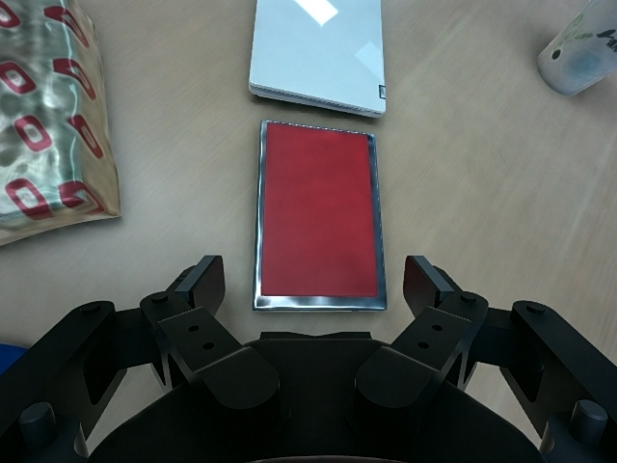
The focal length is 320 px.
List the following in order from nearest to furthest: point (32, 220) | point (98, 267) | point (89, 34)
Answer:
1. point (32, 220)
2. point (98, 267)
3. point (89, 34)

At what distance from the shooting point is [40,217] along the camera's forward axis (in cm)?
15.6

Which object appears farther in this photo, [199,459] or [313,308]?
[313,308]

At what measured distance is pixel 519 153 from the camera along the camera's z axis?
0.268 m

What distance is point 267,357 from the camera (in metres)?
0.079

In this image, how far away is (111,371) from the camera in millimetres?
101

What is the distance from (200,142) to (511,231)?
0.239m

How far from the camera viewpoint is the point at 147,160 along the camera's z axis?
0.201 meters

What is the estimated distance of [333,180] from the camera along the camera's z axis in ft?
0.683

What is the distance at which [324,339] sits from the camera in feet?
0.283

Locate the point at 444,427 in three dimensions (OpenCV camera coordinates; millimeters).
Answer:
(26, 37, 60)

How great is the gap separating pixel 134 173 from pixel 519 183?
0.288 meters

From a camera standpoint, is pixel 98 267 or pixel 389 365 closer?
pixel 389 365

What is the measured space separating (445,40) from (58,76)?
0.299 meters

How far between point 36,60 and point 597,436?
263 millimetres

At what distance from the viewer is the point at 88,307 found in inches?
3.83

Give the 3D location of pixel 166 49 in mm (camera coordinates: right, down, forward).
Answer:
(-100, -127, 226)
